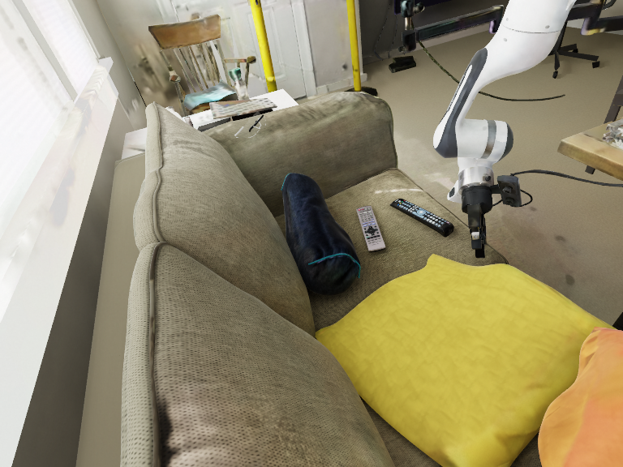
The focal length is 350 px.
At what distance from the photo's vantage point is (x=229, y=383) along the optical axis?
1.191ft

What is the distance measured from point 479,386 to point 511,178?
1.597 ft

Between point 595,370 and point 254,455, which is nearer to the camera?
point 254,455

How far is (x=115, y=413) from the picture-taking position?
47.2cm

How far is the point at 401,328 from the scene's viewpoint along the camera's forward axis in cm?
75.7

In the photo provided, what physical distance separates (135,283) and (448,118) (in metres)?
0.762

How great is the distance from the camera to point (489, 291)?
756mm

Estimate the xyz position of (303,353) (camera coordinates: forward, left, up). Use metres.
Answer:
(0.524, 0.012, -0.181)

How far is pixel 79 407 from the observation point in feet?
2.517

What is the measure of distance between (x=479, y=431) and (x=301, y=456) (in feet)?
1.333

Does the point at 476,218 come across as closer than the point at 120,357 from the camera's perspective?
No

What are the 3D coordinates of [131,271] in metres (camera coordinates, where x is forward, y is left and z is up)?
(0.689, 0.354, -0.074)

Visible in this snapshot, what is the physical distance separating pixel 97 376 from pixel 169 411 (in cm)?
29.5

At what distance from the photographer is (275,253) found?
75.5 cm

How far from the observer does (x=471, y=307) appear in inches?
29.65

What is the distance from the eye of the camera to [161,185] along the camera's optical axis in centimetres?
68.2

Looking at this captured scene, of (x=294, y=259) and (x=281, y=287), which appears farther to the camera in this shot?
(x=294, y=259)
